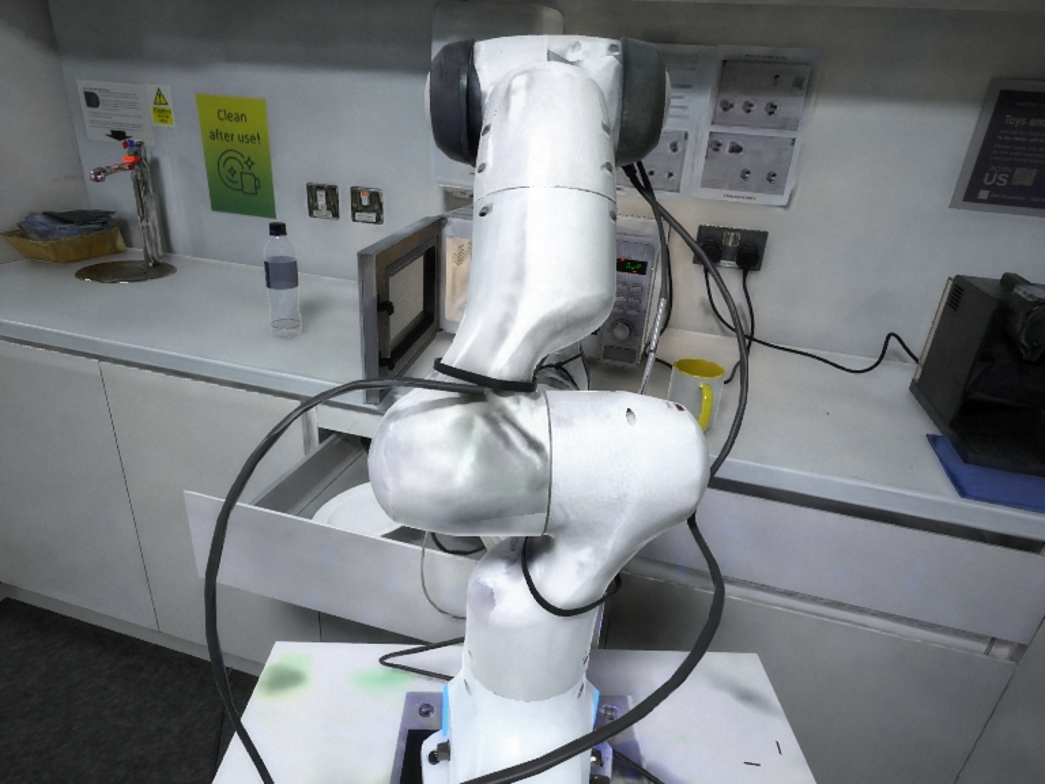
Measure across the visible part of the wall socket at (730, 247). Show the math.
True span ≈ 8.6 cm
Endpoints: (729, 267), (733, 227)
Span in pixels = √((733 - 729)² + (267 - 227)²) = 40 px
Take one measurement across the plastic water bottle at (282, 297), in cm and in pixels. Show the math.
True span ≈ 19.6 cm
Endpoints: (278, 236), (286, 337)
Span in pixels = √((286 - 278)² + (337 - 236)²) = 101 px
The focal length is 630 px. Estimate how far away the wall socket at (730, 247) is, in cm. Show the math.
Depth = focal length · true span / span in pixels = 630 · 8.6 / 40 = 135.4 cm
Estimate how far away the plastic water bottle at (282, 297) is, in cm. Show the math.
Depth = focal length · true span / span in pixels = 630 · 19.6 / 101 = 122.3 cm
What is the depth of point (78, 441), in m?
1.338
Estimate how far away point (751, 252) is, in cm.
134.8
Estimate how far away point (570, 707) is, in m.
0.532
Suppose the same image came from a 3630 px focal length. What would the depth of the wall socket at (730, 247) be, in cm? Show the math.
Depth = focal length · true span / span in pixels = 3630 · 8.6 / 40 = 780.5 cm
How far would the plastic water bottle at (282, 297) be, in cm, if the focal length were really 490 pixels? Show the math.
Depth = focal length · true span / span in pixels = 490 · 19.6 / 101 = 95.1 cm
